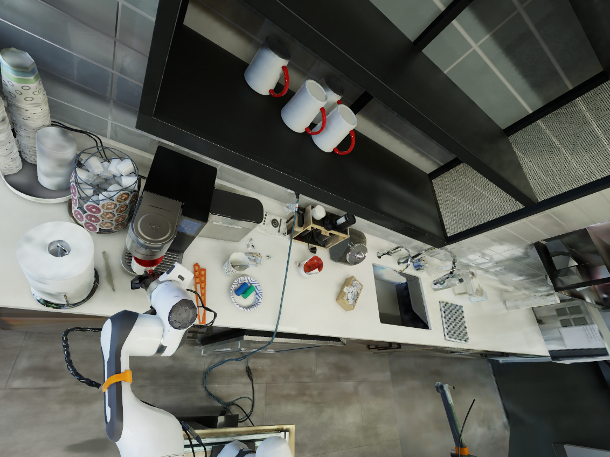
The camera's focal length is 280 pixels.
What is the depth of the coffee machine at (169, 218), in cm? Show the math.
True size ~ 35.7 cm
Edge pixels: (155, 259), (191, 158)
Size in the image = sqrt((191 - 155)**2 + (259 - 158)**2) = 107 px
Distance from the camera = focal length * true size / size in the image = 280 * 35.7 / 107 = 93.4 cm
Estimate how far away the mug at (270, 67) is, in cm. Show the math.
True size ~ 10.6 cm
Edge pixels: (253, 57), (288, 78)
Size in the image = sqrt((288 - 253)**2 + (78 - 57)**2) = 41 px
Distance from the camera = focal length * true size / size in the image = 280 * 10.6 / 41 = 72.4 cm
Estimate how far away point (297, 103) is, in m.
0.726
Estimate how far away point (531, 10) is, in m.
0.668
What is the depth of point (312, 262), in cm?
144.1
